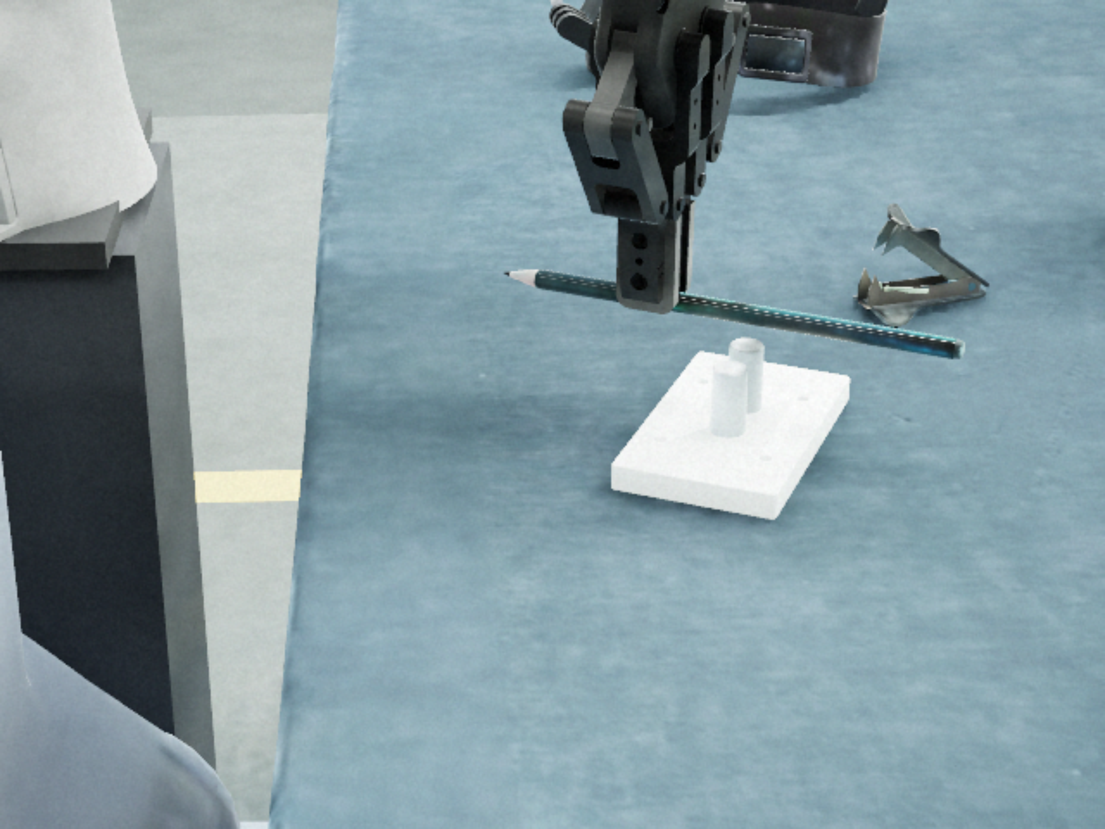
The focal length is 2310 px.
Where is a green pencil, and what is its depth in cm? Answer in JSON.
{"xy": [743, 315], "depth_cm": 82.6}
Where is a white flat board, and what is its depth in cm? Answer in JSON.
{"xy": [722, 417], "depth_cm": 81.9}
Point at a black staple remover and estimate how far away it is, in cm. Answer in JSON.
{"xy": [948, 289], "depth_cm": 94.8}
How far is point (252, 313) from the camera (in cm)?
277.9
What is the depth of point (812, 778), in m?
0.658
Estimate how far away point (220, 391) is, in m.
2.591
